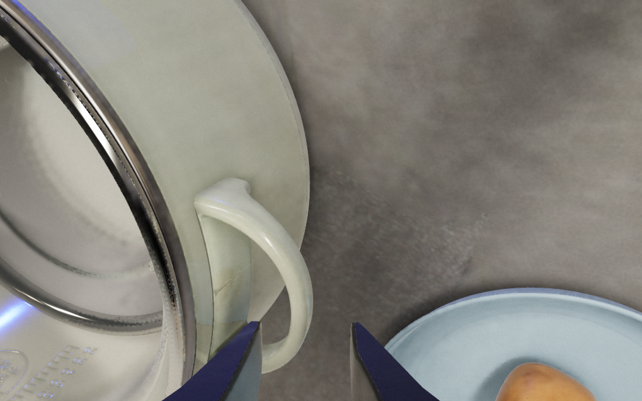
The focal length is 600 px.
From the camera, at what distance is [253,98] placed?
235 millimetres

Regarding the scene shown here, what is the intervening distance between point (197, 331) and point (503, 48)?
0.569 ft

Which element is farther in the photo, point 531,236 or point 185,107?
point 531,236

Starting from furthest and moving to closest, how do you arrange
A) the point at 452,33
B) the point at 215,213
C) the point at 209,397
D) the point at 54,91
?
the point at 452,33 > the point at 215,213 > the point at 54,91 > the point at 209,397

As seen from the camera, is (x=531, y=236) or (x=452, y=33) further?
(x=531, y=236)

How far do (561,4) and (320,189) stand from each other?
143 millimetres

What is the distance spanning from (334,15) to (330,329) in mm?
181

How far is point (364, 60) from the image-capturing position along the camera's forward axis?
281 millimetres

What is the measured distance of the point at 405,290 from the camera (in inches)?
12.89

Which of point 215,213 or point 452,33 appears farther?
point 452,33

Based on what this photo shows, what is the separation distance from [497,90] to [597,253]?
0.304 ft

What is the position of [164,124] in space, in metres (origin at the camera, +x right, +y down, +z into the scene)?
(-0.050, -0.024, 0.189)

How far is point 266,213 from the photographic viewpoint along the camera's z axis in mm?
197

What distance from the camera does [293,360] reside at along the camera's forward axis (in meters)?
0.38

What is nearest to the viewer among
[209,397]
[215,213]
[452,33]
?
[209,397]

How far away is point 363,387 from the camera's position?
5.20 inches

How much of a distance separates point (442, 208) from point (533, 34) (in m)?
0.09

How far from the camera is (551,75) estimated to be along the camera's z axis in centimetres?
25.8

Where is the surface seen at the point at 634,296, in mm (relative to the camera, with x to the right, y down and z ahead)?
(151, 46, 287)

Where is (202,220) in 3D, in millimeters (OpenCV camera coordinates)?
(-39, 7, 198)

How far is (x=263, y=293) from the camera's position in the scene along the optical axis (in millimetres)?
258

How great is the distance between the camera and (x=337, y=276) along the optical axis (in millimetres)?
338

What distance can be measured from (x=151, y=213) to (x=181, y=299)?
0.03 meters
